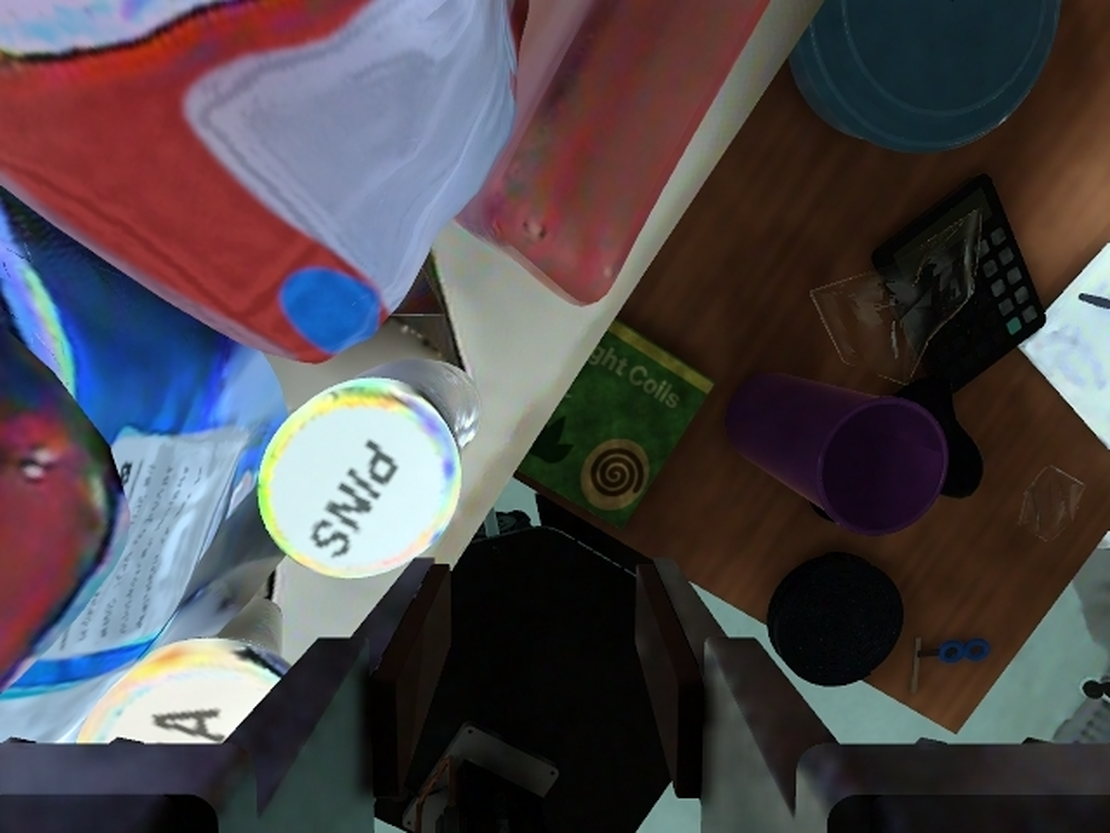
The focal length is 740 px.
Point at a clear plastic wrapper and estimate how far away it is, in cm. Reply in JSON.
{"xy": [1058, 490], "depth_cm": 66.6}
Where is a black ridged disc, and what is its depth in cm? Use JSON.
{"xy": [845, 596], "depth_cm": 64.9}
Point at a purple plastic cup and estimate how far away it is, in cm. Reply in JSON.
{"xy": [816, 448], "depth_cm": 46.8}
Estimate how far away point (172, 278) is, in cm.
17.3
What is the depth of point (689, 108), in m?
0.243
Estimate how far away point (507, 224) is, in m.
0.248
